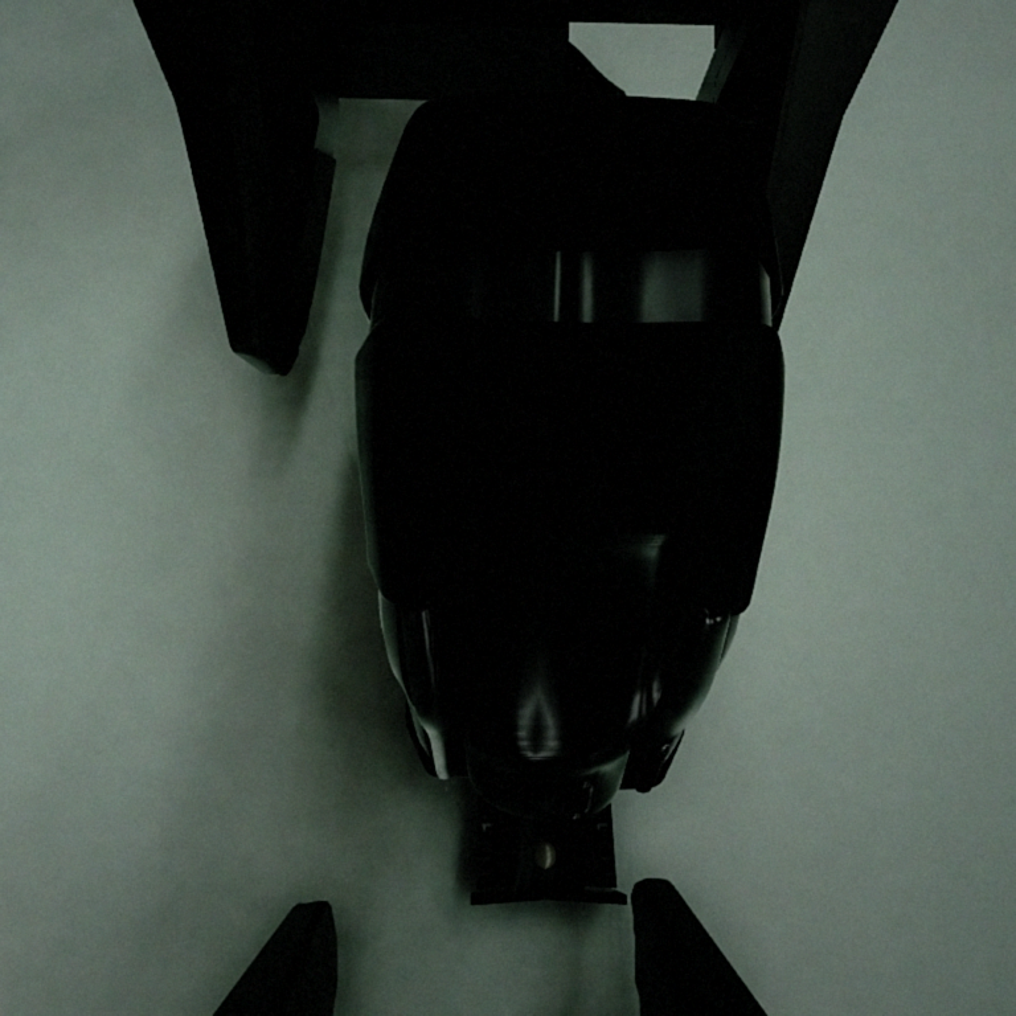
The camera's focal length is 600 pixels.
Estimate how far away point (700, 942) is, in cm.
7.4
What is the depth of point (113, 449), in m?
0.14
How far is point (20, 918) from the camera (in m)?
0.10
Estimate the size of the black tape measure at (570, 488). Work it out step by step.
True size ≈ 11.0 cm
Edge pixels: (570, 92), (570, 900)
Apparent size = 900 - 92 = 808 px
